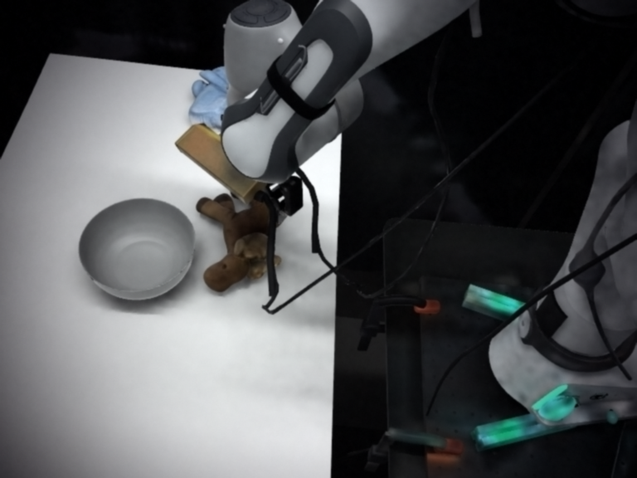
the spot at pixel <573, 107> z distance from camera: 148.9 centimetres
measured depth of the grey bowl at <146, 252>: 96.6 centimetres
the spot at pixel <502, 333> depth value: 85.9 centimetres
depth order the spot at pixel <184, 302> vs the spot at pixel <58, 102> - farther: the spot at pixel <58, 102>
depth to the spot at pixel <597, 368>: 73.8 centimetres
the spot at pixel <286, 241> camera distance: 101.1 centimetres
